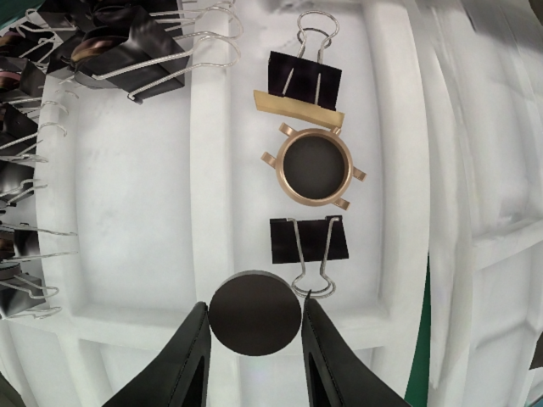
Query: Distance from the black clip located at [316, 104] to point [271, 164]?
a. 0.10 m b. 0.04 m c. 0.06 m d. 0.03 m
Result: b.
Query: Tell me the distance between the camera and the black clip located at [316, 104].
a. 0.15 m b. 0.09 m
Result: a.
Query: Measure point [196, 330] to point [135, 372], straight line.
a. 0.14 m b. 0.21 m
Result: a.
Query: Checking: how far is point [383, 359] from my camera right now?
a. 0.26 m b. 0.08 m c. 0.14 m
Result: c.
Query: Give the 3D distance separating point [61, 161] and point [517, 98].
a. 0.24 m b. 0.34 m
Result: b.
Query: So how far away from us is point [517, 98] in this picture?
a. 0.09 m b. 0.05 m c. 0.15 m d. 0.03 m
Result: c.
